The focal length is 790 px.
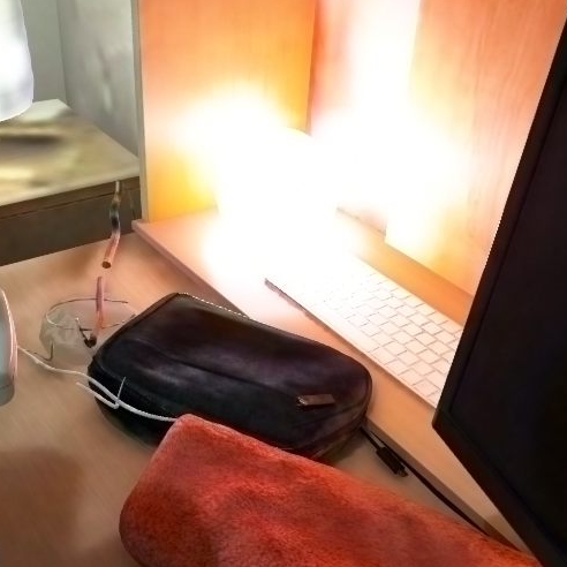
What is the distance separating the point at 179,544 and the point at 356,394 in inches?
8.98

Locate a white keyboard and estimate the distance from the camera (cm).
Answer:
(369, 297), 85.2 cm

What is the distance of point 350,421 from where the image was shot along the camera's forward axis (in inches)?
26.19

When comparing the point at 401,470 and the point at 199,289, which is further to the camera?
the point at 199,289

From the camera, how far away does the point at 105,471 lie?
0.650m

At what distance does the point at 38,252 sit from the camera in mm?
1223

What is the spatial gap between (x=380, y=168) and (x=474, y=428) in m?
0.594

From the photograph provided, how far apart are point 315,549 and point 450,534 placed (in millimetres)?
103

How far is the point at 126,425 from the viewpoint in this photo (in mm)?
681

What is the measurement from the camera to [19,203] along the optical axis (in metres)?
1.168

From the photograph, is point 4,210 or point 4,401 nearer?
point 4,401

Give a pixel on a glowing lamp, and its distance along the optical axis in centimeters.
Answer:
[254, 190], 87.2 centimeters

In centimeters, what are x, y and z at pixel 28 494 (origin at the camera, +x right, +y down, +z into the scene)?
(-20.2, 16.7, 62.5)

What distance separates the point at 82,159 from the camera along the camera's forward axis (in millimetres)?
1309

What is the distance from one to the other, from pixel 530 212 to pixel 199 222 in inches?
25.65

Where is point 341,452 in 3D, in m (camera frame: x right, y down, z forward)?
(0.051, 0.147, 0.683)

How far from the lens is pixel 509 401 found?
41.4 centimetres

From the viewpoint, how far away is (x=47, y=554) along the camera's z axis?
1.892 feet

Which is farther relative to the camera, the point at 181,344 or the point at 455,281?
the point at 455,281
